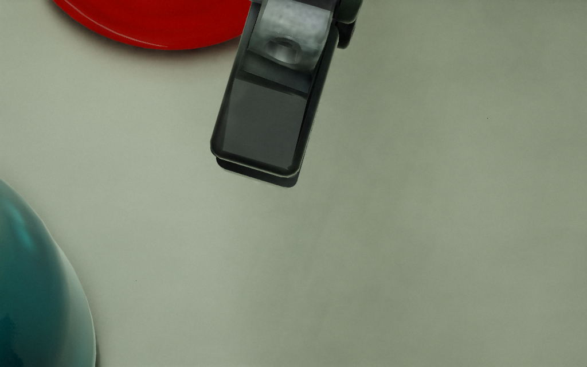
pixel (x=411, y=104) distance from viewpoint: 55 centimetres
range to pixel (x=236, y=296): 51 centimetres
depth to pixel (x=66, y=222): 51 centimetres
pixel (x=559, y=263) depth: 53 centimetres
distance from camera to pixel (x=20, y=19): 55 centimetres
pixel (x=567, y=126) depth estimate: 55 centimetres
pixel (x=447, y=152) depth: 54 centimetres
